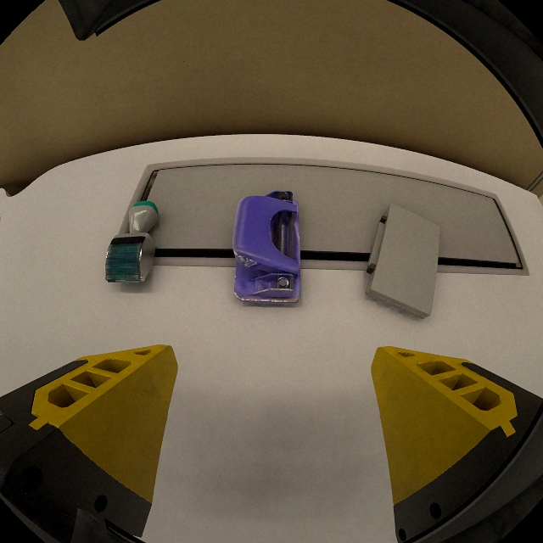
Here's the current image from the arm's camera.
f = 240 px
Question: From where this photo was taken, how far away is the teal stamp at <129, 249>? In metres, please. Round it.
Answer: approx. 0.17 metres

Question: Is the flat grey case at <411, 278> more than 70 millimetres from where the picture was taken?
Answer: yes

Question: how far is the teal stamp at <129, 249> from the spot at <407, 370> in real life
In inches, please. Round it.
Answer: approx. 8 inches

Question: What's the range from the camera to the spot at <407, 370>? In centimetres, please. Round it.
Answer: approx. 6 centimetres

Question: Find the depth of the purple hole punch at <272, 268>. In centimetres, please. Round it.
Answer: approx. 17 centimetres

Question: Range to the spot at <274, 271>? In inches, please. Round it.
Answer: approx. 7 inches

